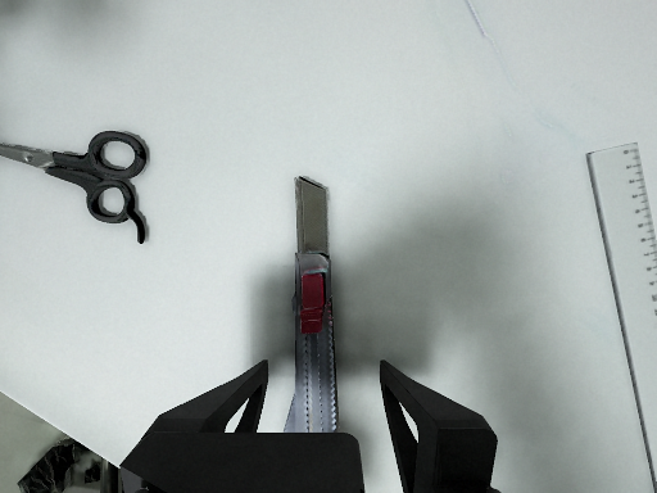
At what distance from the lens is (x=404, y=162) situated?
168mm

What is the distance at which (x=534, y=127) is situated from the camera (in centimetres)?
16.9

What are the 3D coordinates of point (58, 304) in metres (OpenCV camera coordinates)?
(-0.177, 0.038, 0.166)

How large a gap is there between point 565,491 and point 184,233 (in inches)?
12.46

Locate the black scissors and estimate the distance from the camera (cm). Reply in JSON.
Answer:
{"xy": [85, 181], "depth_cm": 15.8}

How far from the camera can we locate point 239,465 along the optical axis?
0.074m

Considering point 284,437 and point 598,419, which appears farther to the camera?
point 598,419

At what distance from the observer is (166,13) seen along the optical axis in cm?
16.2

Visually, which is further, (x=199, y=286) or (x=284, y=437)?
(x=199, y=286)

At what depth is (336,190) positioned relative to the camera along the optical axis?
0.167 meters

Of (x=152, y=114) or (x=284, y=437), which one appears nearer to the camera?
(x=284, y=437)

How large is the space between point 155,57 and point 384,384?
24.8 cm

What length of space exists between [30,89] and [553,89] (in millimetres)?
340

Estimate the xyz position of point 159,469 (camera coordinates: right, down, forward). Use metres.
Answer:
(-0.049, 0.064, 0.073)

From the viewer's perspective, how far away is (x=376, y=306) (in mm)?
170

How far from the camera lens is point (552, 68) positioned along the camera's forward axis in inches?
6.60

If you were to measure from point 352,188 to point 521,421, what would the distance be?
7.81 inches

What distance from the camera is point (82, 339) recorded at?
0.549 ft
